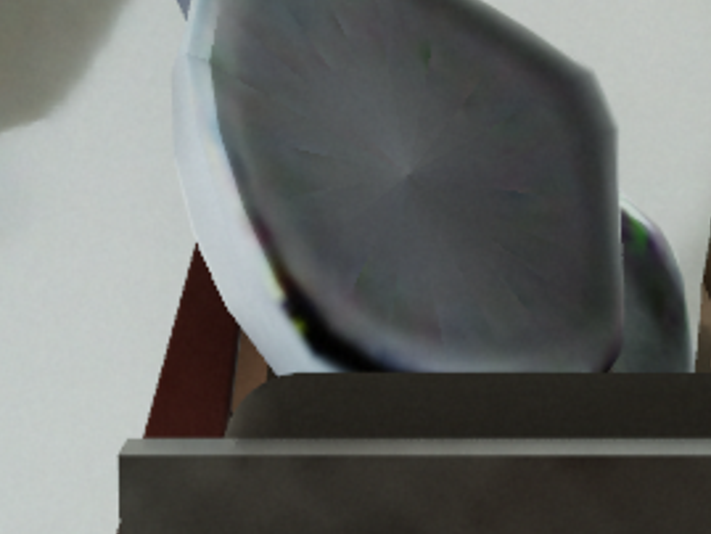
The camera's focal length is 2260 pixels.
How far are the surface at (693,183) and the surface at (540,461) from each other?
188 mm
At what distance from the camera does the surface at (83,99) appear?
253 mm
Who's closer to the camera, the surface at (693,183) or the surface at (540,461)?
the surface at (540,461)
